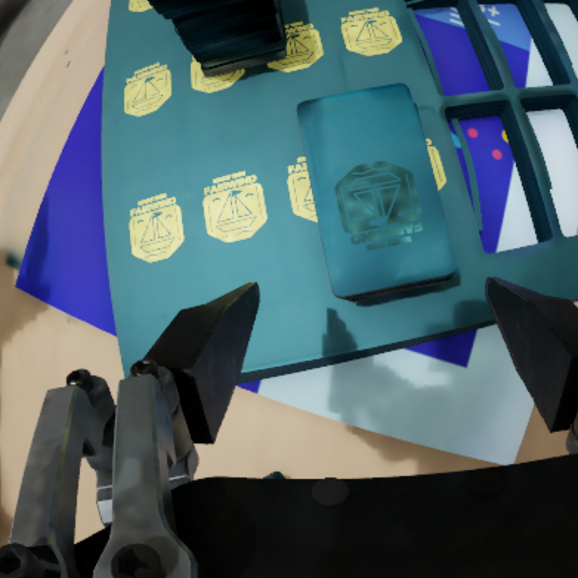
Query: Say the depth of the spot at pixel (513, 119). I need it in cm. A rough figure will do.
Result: 20 cm.
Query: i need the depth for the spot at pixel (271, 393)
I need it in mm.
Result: 227 mm.
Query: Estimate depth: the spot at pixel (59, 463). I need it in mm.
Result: 45 mm.
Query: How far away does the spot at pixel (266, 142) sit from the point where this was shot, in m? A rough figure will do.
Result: 0.22 m.
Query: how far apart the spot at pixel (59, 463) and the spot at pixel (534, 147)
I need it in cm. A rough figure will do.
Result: 24 cm.
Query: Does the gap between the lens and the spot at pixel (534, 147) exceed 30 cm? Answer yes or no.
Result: No.
